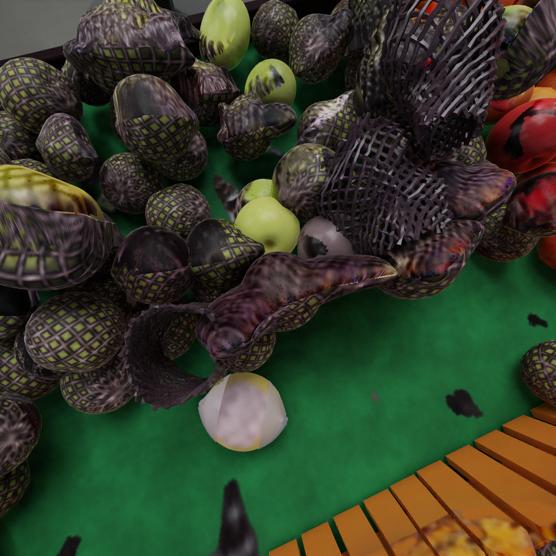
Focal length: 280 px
What's the camera's distance to the dark net sleeve at (414, 99) in cm? Number only.
20.2
Given 60 centimetres, is the netted fruit at (170, 128) nearer the camera than that?
yes
More than 50 centimetres between the camera and the spot at (177, 303)?
no
How much distance lies between the netted fruit at (170, 128) and the spot at (478, 245), point to point in cm? Number only.
37.8
